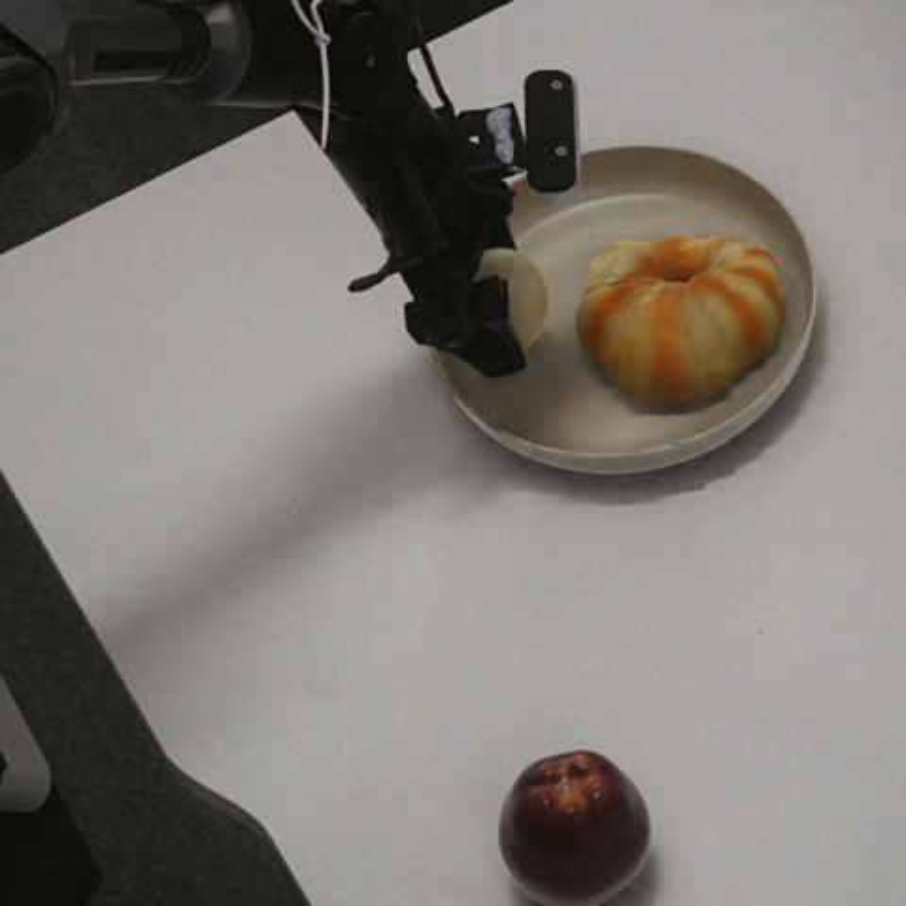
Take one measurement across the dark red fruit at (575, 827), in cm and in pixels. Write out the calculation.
Real size ~ 7.4 cm
Opposite edges: (498, 827), (651, 827)
Size in pixels = 651 - 498 = 153 px
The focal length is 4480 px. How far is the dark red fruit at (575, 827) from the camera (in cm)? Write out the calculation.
Distance from the camera = focal length * real size / size in pixels = 4480 * 7.4 / 153 = 216.7 cm
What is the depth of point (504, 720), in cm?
225.0
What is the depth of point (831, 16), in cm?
249.4
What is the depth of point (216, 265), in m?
2.449
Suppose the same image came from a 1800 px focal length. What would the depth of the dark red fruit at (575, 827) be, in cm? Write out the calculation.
Distance from the camera = focal length * real size / size in pixels = 1800 * 7.4 / 153 = 87.1 cm
